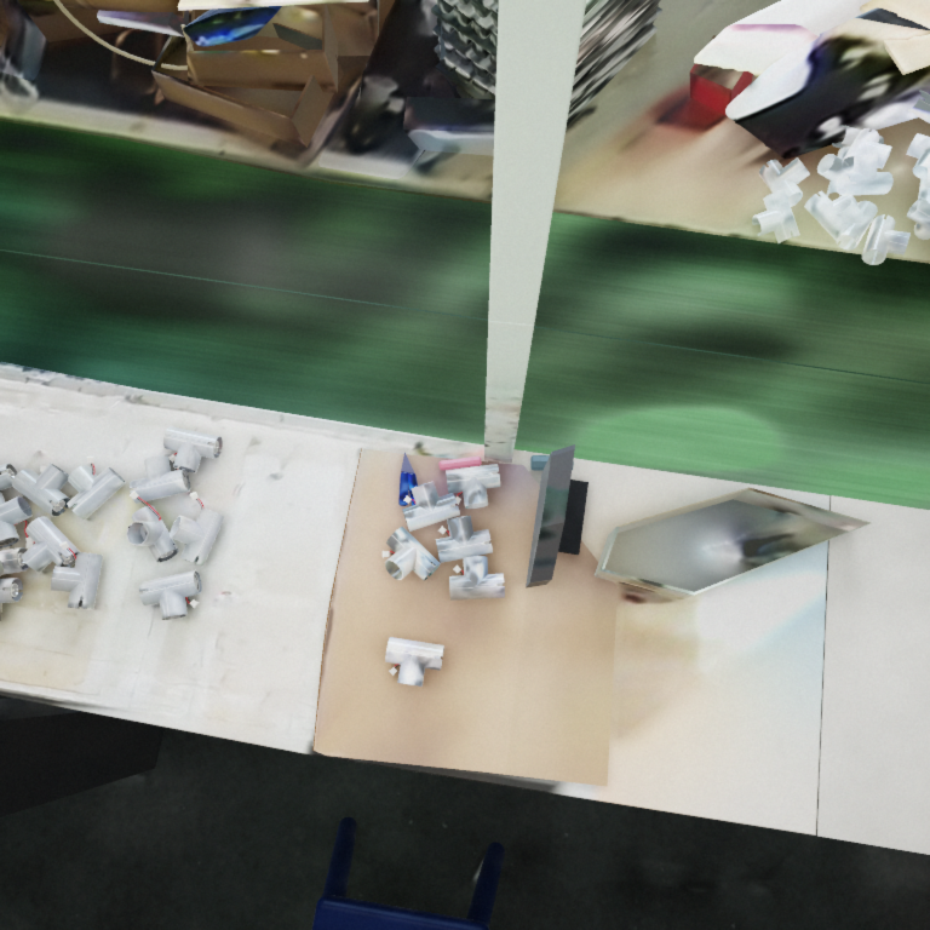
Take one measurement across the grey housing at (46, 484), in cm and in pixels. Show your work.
Real span ≈ 5.6 cm
Edge pixels: (33, 502), (59, 468)
Span in the image = √((59 − 33)² + (502 − 468)²) = 43 px
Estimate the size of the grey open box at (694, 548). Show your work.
Real span ≈ 31.8 cm
Edge pixels: (599, 577), (828, 509)
Span in the image = √((828 − 599)² + (577 − 509)²) = 239 px
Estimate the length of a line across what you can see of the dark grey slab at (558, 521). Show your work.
Real span ≈ 16.8 cm
Edge pixels: (551, 579), (569, 445)
Span in the image = √((569 − 551)² + (579 − 445)²) = 135 px
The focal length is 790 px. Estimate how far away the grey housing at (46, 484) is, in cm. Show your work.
Depth = focal length × real span / span in the image = 790 × 5.6 / 43 = 102.9 cm
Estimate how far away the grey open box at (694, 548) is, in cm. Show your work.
Depth = focal length × real span / span in the image = 790 × 31.8 / 239 = 105.1 cm
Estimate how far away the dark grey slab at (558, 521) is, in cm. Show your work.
Depth = focal length × real span / span in the image = 790 × 16.8 / 135 = 98.3 cm
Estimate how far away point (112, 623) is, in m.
1.066
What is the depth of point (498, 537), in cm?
109.1
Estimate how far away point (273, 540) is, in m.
1.094
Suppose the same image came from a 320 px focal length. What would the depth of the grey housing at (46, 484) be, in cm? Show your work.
Depth = focal length × real span / span in the image = 320 × 5.6 / 43 = 41.7 cm
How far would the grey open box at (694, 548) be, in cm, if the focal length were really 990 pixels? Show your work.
Depth = focal length × real span / span in the image = 990 × 31.8 / 239 = 131.7 cm
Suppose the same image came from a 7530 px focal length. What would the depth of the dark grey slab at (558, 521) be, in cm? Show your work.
Depth = focal length × real span / span in the image = 7530 × 16.8 / 135 = 937.1 cm
